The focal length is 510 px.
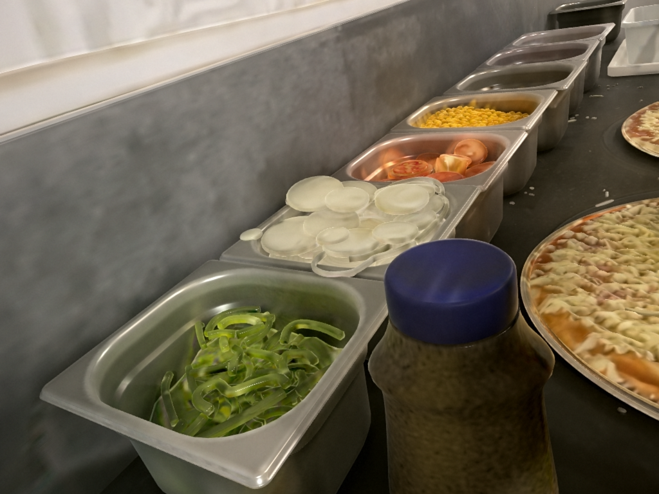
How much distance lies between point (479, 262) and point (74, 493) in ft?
1.039

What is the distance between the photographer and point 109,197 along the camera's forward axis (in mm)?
352

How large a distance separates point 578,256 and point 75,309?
427mm

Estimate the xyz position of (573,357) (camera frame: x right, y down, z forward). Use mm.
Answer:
(185, 84, 390)

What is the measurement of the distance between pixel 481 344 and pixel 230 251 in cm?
27.0

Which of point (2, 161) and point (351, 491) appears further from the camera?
point (351, 491)

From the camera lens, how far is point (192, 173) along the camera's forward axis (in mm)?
410

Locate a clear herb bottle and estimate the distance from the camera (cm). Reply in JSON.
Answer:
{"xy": [492, 436], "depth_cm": 23.6}

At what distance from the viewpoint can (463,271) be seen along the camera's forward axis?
0.716 feet

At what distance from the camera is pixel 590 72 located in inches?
38.44

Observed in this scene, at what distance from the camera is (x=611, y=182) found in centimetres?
64.1

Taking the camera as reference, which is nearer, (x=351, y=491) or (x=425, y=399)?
(x=425, y=399)

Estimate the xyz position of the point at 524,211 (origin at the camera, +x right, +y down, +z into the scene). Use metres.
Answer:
(0.234, -0.042, 0.618)

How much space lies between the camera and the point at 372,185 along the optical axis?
500 millimetres

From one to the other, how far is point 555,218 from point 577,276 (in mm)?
157

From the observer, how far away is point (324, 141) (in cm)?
55.9

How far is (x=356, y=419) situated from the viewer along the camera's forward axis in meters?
0.329

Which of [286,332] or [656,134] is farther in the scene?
[656,134]
